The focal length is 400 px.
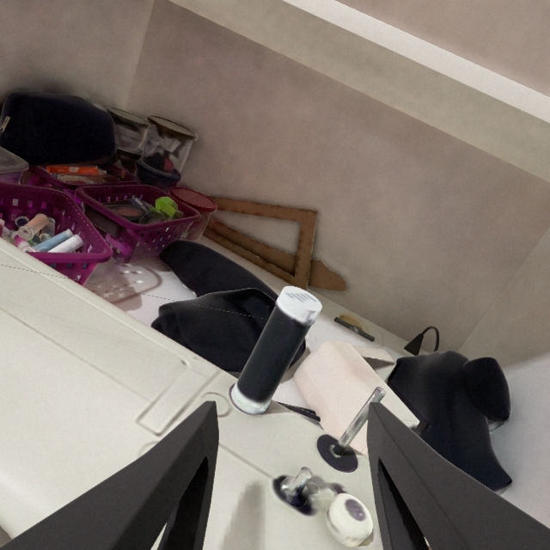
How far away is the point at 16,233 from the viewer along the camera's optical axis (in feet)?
1.775

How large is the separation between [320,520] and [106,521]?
10.9cm

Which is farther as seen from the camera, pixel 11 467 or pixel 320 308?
pixel 320 308

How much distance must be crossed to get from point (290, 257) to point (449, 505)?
806 mm

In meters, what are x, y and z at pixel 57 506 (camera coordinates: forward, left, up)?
(0.116, 0.063, -0.067)

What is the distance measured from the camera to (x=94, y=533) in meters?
0.056

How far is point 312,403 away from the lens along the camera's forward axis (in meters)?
0.515

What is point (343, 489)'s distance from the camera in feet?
0.531

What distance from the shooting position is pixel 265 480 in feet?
0.492

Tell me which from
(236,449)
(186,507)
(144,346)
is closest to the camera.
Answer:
(186,507)

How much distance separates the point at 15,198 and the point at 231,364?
0.375 meters

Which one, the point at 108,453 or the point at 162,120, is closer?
the point at 108,453

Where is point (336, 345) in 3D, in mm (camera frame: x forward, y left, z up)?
(546, -84, -97)

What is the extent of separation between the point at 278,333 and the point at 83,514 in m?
0.107

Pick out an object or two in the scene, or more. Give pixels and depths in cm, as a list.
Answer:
- black thread spool [249, 383]: 17.3 cm
- clear jar [168, 161]: 79.4 cm
- navy zip pouch [62, 120]: 64.8 cm

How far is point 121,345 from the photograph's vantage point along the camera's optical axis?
0.182 metres

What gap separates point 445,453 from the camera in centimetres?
45.5

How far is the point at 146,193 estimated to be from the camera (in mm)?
769
